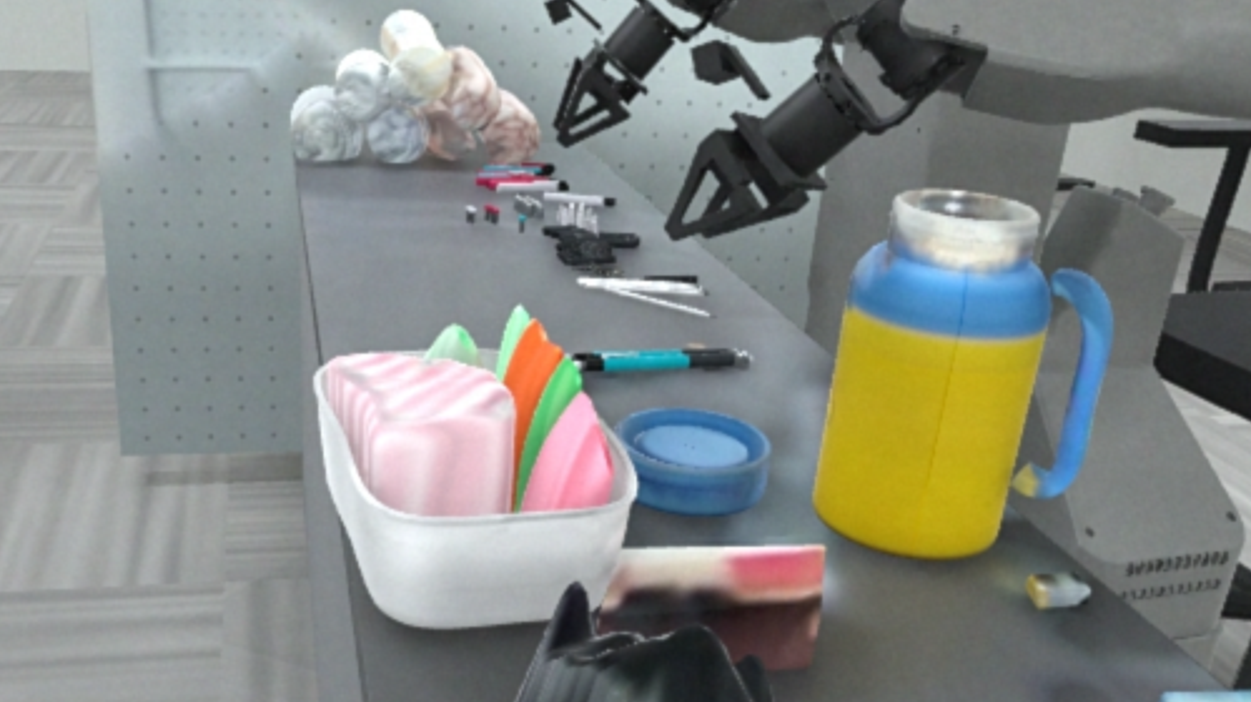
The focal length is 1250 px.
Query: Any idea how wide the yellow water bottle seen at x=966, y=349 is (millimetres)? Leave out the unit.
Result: 129
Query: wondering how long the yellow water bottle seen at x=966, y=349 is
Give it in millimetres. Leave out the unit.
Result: 196
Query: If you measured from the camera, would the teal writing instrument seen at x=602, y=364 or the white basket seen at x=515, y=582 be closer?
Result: white basket
